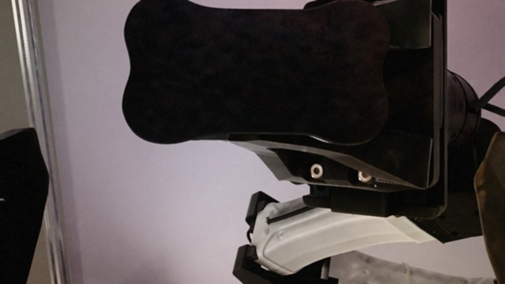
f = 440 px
right of the claw: the whiteboard eraser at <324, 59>? Reply YES or NO.
YES
right of the claw: the point at <216, 89>? Reply YES or NO.
NO
right of the claw: the point at <343, 47>? Reply YES or NO.
YES
right of the claw: the point at <294, 210>? Reply YES or NO.
YES
If the hand keeps moving straight where it points, how far until the fingertips are level with the whiteboard eraser? Answer in inches. Tell me briefly.
Still 1.5 inches.
Given the gripper's current pointing direction, how far ahead of the fingertips is the point at <343, 47>? Answer in inches. Tell me briefly.
The point at <343, 47>: 1.5 inches.
Project the fingertip-to-point at <294, 210> vector onto the approach axis: how long is it? Answer in inches. Tell me briefly.
8.8 inches more.
The point at <216, 89>: still ahead of the fingertips after they advance 1.9 inches in the direction they face? Reply YES or NO.
NO
